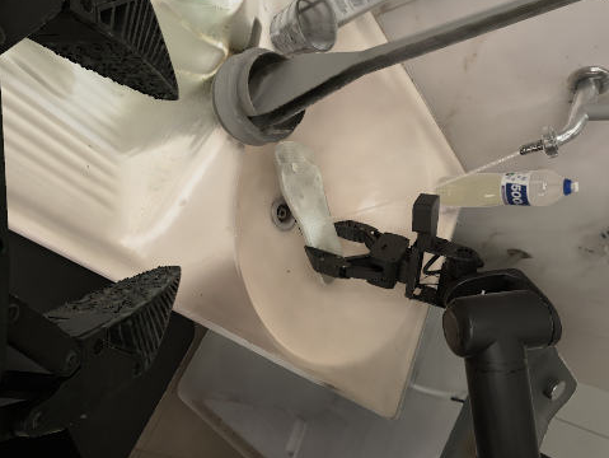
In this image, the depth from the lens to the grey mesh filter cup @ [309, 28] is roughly 0.484 m.
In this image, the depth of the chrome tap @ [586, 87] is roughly 0.497 m.
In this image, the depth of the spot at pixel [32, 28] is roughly 0.092 m.
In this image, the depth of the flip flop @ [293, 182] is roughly 0.628 m.
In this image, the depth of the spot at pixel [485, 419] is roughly 0.494 m.
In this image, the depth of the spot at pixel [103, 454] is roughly 0.929 m.
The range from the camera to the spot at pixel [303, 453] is 0.919 m.
